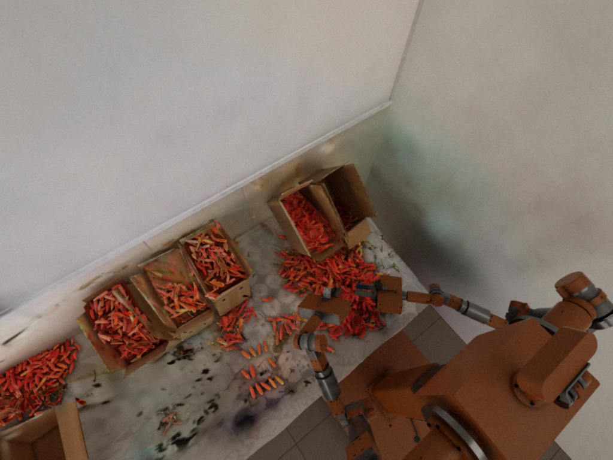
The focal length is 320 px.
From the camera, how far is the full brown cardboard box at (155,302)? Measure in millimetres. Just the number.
1116
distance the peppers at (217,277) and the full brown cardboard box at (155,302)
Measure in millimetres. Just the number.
222
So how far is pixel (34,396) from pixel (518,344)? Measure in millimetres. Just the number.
1572
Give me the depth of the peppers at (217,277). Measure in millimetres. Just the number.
1170
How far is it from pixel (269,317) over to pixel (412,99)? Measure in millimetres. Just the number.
1096
